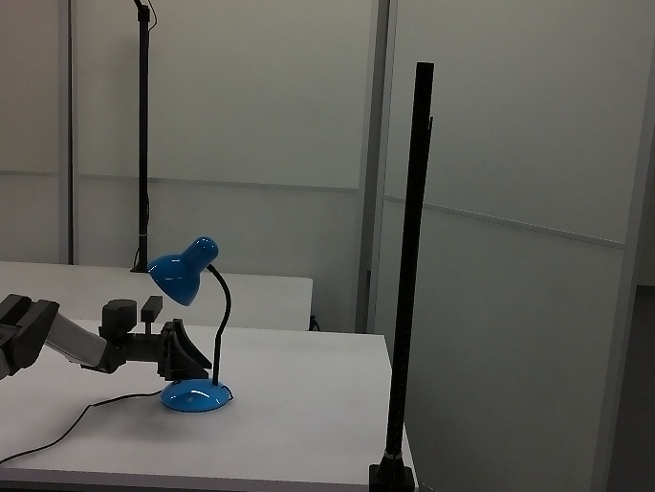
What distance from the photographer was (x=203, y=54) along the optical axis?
8.288 ft

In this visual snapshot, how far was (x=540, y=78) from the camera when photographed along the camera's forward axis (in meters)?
2.076

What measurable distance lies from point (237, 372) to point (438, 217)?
96.2cm

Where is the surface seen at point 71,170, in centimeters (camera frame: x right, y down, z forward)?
(-88.2, -25.8, 259.1)

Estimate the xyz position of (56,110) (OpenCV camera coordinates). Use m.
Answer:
(-0.908, -0.454, 2.527)

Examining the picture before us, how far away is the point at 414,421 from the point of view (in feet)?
8.448

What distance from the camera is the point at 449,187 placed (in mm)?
2359

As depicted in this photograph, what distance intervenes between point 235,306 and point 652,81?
50.81 inches

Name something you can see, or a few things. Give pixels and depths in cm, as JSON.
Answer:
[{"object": "blue lamp", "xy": [184, 270], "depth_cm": 143.2}]

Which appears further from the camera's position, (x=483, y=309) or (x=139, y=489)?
(x=483, y=309)

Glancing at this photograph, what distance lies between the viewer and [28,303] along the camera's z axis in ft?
4.246

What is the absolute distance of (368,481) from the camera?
4.197 feet

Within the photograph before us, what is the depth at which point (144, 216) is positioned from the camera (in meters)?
2.553

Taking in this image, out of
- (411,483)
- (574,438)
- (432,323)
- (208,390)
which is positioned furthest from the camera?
(432,323)

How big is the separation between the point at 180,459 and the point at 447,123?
4.673 feet

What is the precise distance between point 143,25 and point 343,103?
703 mm

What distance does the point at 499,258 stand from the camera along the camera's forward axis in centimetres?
223.8

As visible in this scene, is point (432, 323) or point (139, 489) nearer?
point (139, 489)
